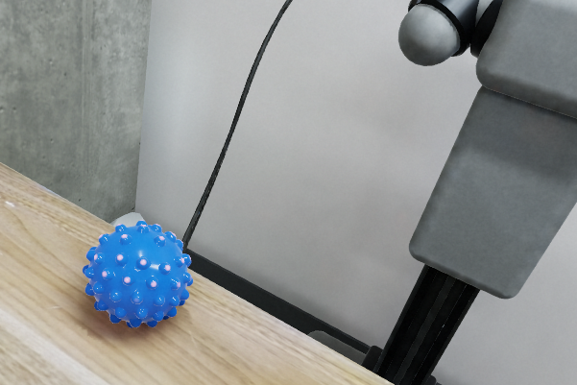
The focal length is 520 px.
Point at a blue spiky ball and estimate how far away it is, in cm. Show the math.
Position in the image: (148, 280)
Edges: (89, 278), (187, 270)
Span in pixels = √((187 − 89)² + (278 − 270)²) = 98 px
Real span ≈ 5.4 cm
Distance = focal length × real span ÷ span in pixels = 520 × 5.4 ÷ 98 = 28.7 cm
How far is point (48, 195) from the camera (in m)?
0.408
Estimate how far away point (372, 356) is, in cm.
117.4
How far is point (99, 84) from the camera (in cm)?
131.6
